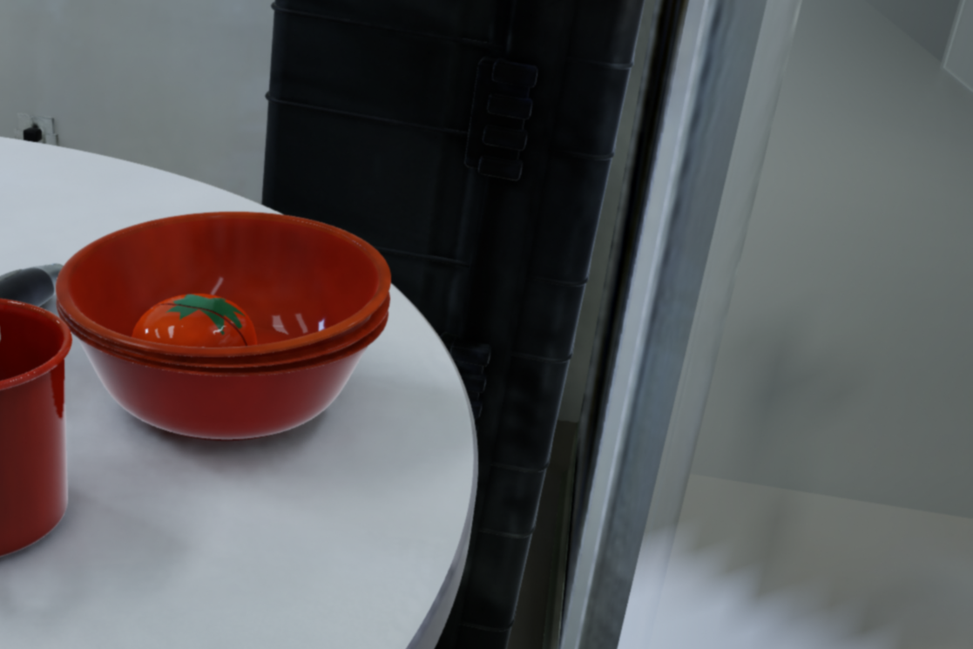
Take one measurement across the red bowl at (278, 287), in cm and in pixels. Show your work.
True span: about 16.0 cm
Opposite edges: (55, 285), (390, 285)
Span in pixels = 390 - 55 = 335 px
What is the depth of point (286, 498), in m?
0.532
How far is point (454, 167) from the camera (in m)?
1.146
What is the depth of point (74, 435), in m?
0.564
